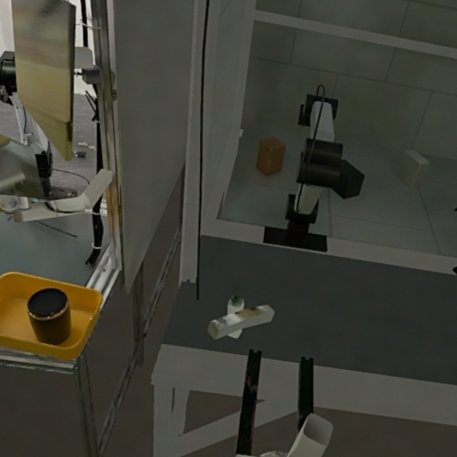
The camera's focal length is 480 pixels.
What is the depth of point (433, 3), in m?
1.837
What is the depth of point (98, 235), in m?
1.236
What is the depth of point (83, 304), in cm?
114.3
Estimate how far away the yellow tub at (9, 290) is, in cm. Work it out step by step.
Real span: about 16.9 cm
Opposite edges: (25, 351), (42, 277)
Apparent span = sqrt((42 - 25)^2 + (351 - 277)^2) = 76 px
Depth = focal length * real span / apparent span = 480 * 16.9 / 76 = 106.7 cm
